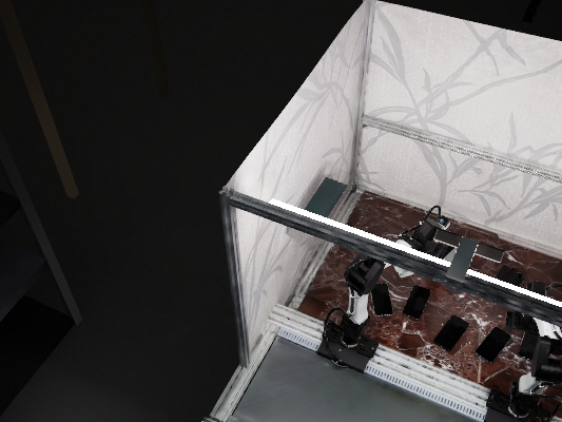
A straight line from the black phone at (491, 341) to the surface at (544, 413) would be 1.0 ft long.
The estimated depth of the surface at (463, 361) from the camera is 8.0 ft.
Seen from the camera, the black phone at (491, 341) lies at a depth of 8.1 ft.
The camera's distance to the surface at (544, 413) comes out to 7.5 ft.
Seen from the camera, the surface at (394, 421) lies at a depth of 7.5 ft.
